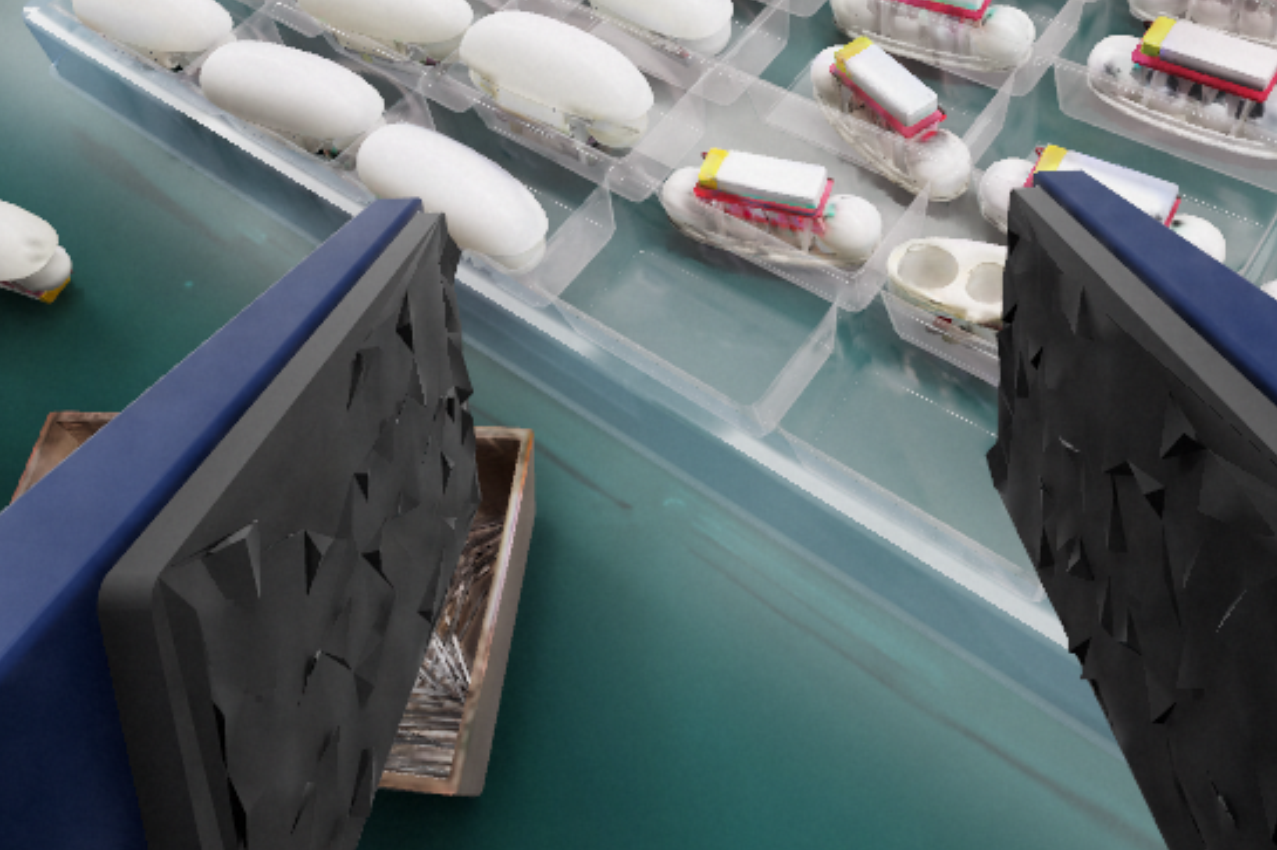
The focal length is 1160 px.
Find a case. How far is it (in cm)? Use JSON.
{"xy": [514, 45], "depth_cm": 31.3}
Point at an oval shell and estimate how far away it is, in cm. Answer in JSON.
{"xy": [1, 228], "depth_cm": 33.4}
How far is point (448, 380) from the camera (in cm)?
8.6
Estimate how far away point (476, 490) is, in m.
0.092
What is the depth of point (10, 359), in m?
0.353
